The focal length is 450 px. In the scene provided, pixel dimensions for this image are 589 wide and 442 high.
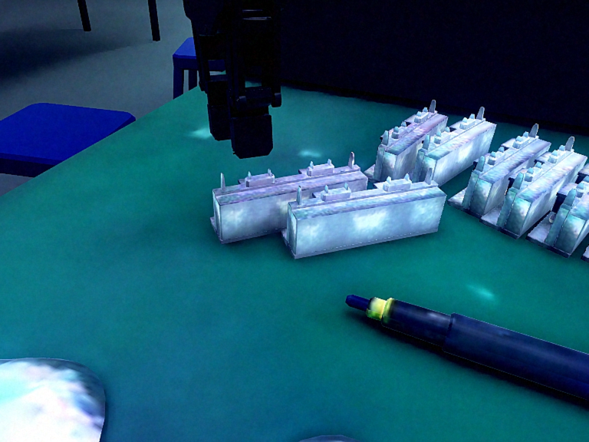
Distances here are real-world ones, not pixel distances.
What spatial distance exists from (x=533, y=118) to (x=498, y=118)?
3.0 cm

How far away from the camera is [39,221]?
25.3cm

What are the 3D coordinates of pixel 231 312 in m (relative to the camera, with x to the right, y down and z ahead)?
(-0.028, 0.041, 0.203)

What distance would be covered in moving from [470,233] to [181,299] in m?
0.165

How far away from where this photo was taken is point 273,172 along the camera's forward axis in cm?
31.1

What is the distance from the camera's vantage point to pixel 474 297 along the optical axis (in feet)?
0.715

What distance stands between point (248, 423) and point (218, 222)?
108 mm

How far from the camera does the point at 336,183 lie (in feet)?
0.826

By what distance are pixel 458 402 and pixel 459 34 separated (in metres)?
0.317

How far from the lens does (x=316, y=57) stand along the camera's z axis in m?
0.433

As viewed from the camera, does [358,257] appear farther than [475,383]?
Yes

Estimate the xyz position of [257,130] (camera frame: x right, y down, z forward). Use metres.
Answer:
(-0.017, -0.041, 0.205)

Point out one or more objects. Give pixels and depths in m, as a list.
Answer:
- marker pen (488, 340): 0.176 m

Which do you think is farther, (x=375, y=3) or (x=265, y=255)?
(x=375, y=3)

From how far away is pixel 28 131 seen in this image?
1018 millimetres

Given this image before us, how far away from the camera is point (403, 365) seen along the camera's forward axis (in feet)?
0.601

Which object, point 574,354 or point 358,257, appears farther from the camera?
point 358,257

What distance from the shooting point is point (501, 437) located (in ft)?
0.523
